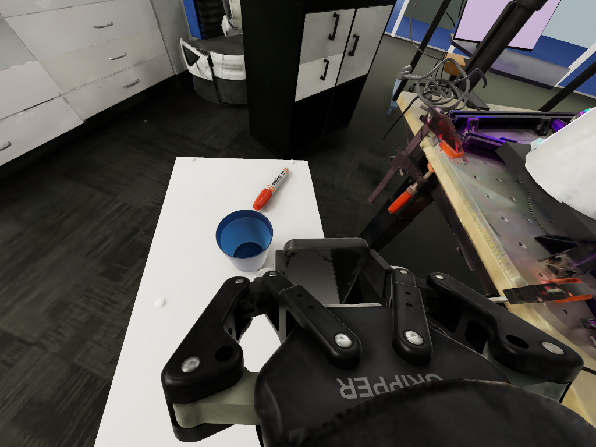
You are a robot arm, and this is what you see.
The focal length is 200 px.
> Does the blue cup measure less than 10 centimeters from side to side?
Yep
